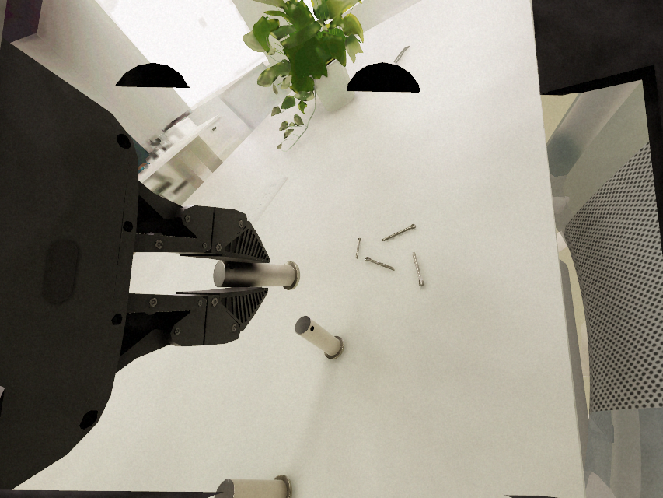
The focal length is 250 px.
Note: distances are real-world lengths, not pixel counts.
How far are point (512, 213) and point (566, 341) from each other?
0.15 meters

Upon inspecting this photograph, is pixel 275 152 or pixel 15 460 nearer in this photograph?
pixel 15 460

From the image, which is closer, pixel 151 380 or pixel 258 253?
pixel 258 253

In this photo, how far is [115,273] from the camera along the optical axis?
0.07 m

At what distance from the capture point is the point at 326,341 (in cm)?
26.7

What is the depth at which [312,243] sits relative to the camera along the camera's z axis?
1.478 ft

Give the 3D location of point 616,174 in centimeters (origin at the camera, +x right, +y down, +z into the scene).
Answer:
(30.0, -7.8, 23.5)

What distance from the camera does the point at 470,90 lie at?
0.50m

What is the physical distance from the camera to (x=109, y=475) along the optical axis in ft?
1.17

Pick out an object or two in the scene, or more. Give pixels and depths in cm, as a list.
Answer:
- potted plant (324, 75): 78.8 cm

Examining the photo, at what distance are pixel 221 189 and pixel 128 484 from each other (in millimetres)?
822

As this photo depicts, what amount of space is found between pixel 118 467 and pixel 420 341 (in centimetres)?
42.9

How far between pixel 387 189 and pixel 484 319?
0.28 metres

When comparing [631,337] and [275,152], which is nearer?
[631,337]

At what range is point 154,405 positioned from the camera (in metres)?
0.40

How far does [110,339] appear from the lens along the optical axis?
0.07 metres

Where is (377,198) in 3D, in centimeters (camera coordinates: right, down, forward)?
(8.4, -8.9, 43.4)

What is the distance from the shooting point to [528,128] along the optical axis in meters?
0.35
